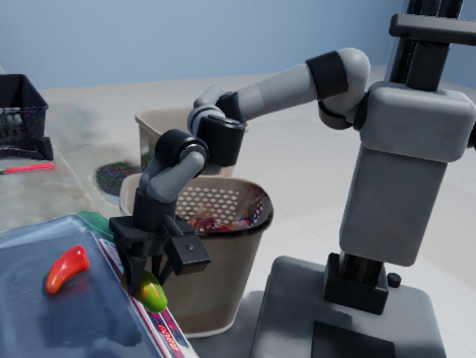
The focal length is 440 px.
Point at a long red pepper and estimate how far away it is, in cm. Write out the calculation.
Location: (57, 274)
Opposite edges: (45, 282), (86, 253)
Size in the image = √((86 - 45)² + (282 - 253)²) = 50 px
True size ≈ 7.6 cm
Depth = focal length × true size / size in the image = 440 × 7.6 / 50 = 66.9 cm
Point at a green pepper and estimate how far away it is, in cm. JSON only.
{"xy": [145, 292], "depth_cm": 59.3}
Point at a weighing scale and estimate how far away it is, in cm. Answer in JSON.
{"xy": [76, 341], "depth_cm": 61.0}
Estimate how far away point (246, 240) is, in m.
1.195
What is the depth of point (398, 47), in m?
0.988
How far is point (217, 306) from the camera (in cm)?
129.9
